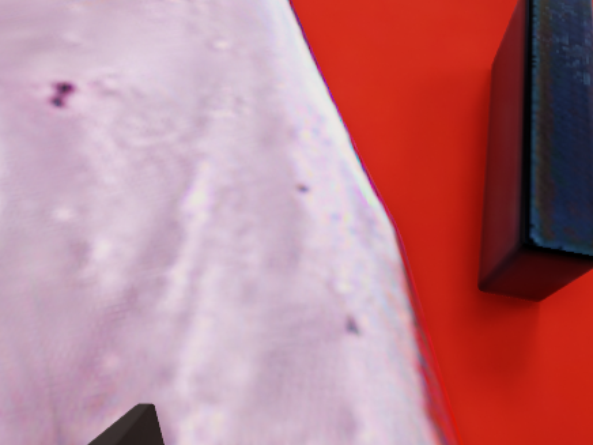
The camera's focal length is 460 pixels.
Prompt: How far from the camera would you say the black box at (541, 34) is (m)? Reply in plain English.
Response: I'd say 0.202 meters.

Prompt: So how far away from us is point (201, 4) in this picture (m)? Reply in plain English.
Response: Close to 0.322 meters.

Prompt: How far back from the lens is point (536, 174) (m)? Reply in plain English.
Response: It's roughly 0.175 meters from the lens.

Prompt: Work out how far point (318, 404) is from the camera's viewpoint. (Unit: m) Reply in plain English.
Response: About 0.216 meters.

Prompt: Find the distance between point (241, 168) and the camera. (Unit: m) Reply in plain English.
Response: Maybe 0.268 meters.

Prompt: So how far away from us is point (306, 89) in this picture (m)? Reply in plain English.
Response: Point (306, 89) sits about 0.285 meters away.

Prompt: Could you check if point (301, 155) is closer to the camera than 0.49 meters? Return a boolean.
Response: True

